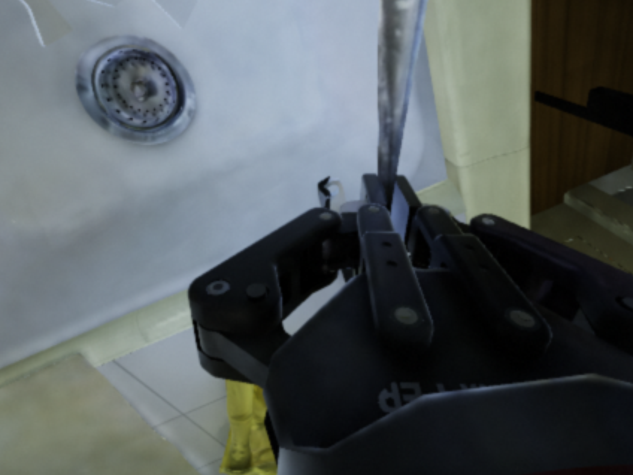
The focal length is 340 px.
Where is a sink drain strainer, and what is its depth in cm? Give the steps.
Position in the image: (147, 75)
Endpoints: (135, 45), (135, 129)
Apparent size = 129 − 45 = 84 px
True size ≈ 8.7 cm
Depth = focal length × true size ÷ apparent size = 340 × 8.7 ÷ 84 = 35.2 cm
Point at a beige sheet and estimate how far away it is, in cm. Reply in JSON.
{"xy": [76, 430], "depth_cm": 31.6}
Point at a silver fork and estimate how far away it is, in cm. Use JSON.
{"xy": [408, 0], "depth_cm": 13.4}
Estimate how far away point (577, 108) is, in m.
0.480
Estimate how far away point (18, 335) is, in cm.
29.9
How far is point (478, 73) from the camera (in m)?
0.222
